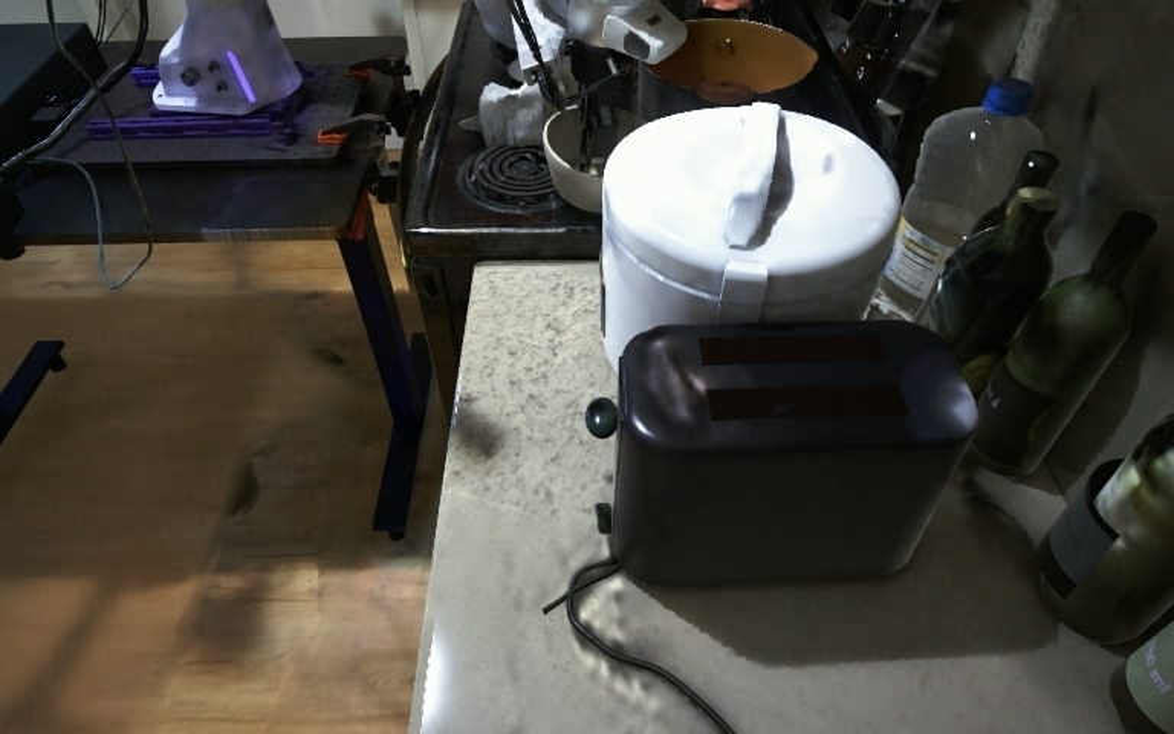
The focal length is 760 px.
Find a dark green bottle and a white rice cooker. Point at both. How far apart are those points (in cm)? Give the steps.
Dark green bottle: at (1081, 315), depth: about 60.8 cm
White rice cooker: at (826, 222), depth: about 61.9 cm
Offset across the image: about 21.5 cm
Depth offset = 61.9 - 60.8 = 1.1 cm
Straight-line distance = sqrt(offset across the image^2 + depth offset^2) = sqrt(21.5^2 + 1.1^2) = 21.5 cm
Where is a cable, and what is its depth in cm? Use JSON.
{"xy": [42, 147], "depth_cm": 110.3}
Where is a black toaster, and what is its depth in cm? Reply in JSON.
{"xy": [777, 459], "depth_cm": 54.2}
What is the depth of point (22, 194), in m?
1.095
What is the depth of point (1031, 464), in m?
0.728
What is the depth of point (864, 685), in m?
0.606
